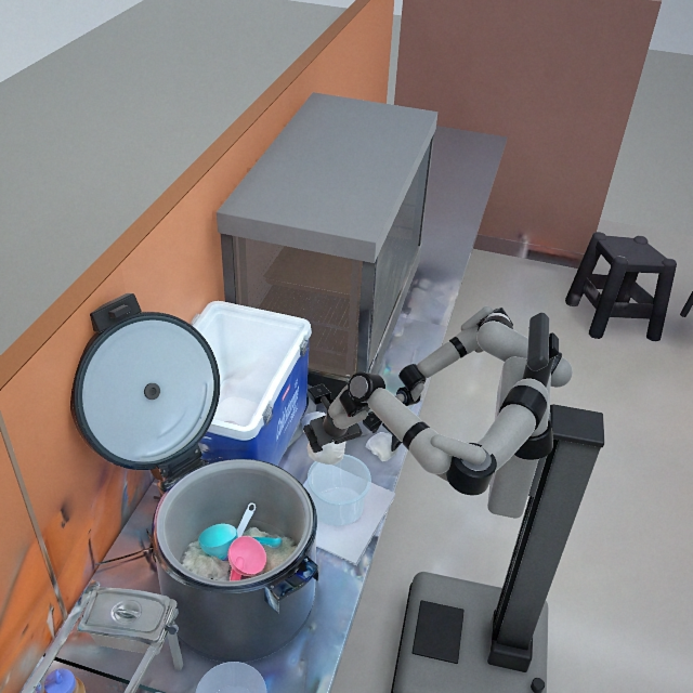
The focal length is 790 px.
- How far into the scene is the pink scoop at (x=246, y=548), counting from the camera in metres? Just the number.
= 1.96
- How far does the camera sit from point (x=689, y=414) in metres? Just the number.
= 3.74
- What's the camera depth reading for the rice cooker inner pot at (x=224, y=501) in metres? Just the number.
= 2.01
- Need depth of the black rice cooker at (x=169, y=406) from the camera. Report lengths in metres. Just the number.
= 1.89
- please estimate depth for point (x=508, y=680)
Report lengths in metres. Just the number.
= 2.48
- Kindly provide the distance between the white sheet at (x=348, y=536) and the black rice cooker at (x=169, y=406). Report lengths in metres. Just the number.
= 0.64
- Could you check if the white sheet at (x=348, y=536) is closer to the camera than 1.3 metres?
= No.
